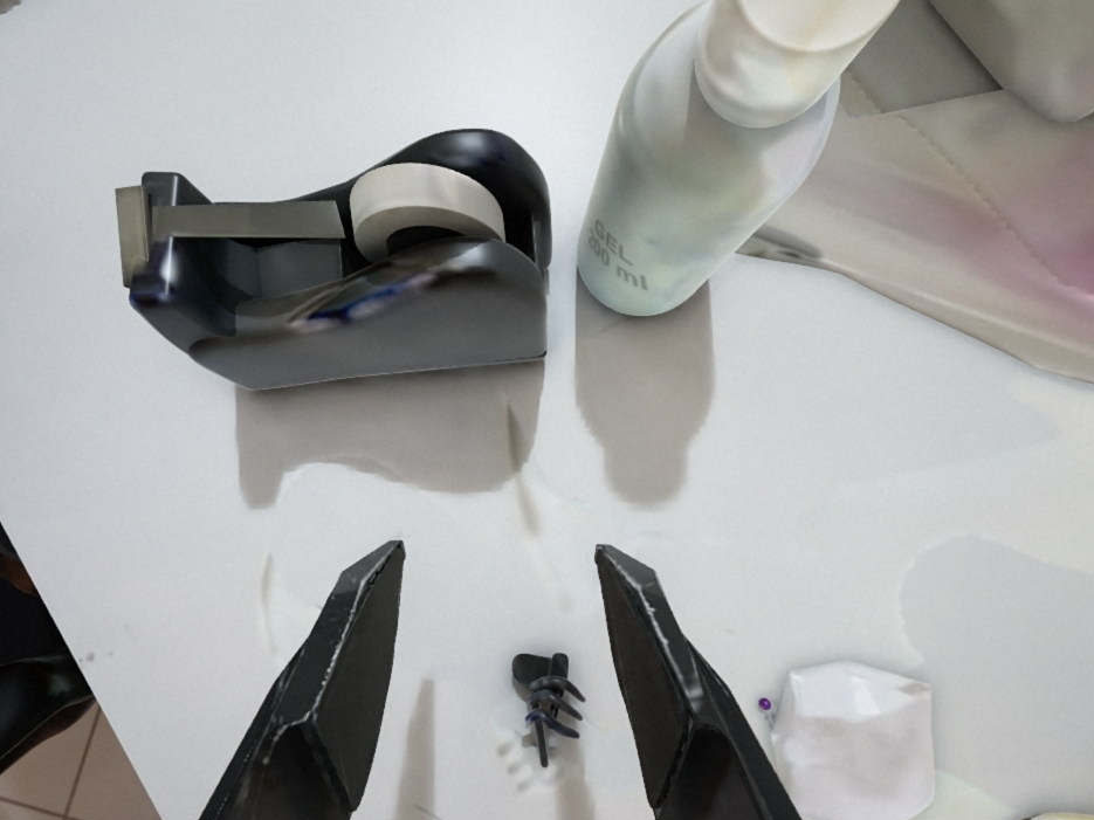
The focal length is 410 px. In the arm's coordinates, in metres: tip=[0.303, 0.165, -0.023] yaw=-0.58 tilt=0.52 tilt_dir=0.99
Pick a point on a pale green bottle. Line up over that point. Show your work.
Pale green bottle: pixel (682, 186)
Going straight down, the gripper lands at: (501, 520)
Error right in the image ≈ 0.049 m
Error up in the image ≈ 0.098 m
Image right, in the arm's axes = (cos(yaw), sin(yaw)) = (cos(-0.58), sin(-0.58)) = (0.836, -0.548)
Image up, in the arm's axes = (-sin(yaw), cos(yaw)) = (0.548, 0.836)
Move = error right * image right + error up * image up = 0.049 * (0.836, -0.548) + 0.098 * (0.548, 0.836) = (0.095, 0.055) m
Target = tip + move = (0.303, 0.165) + (0.095, 0.055) = (0.398, 0.220) m
Distance to move = sqrt(0.095^2 + 0.055^2) = 0.110 m
Lined up already (within 0.02 m)? 0.110 >= 0.02, so no
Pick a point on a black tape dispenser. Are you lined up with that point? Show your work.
Black tape dispenser: pixel (428, 222)
Going straight down, the gripper lands at: (501, 520)
Error right in the image ≈ -0.020 m
Error up in the image ≈ 0.089 m
Image right, in the arm's axes = (cos(yaw), sin(yaw)) = (cos(-0.58), sin(-0.58)) = (0.836, -0.548)
Image up, in the arm's axes = (-sin(yaw), cos(yaw)) = (0.548, 0.836)
Move = error right * image right + error up * image up = -0.020 * (0.836, -0.548) + 0.089 * (0.548, 0.836) = (0.032, 0.085) m
Target = tip + move = (0.303, 0.165) + (0.032, 0.085) = (0.335, 0.250) m
Distance to move = sqrt(0.032^2 + 0.085^2) = 0.091 m
Lined up (within 0.02 m)? 0.091 >= 0.02, so no
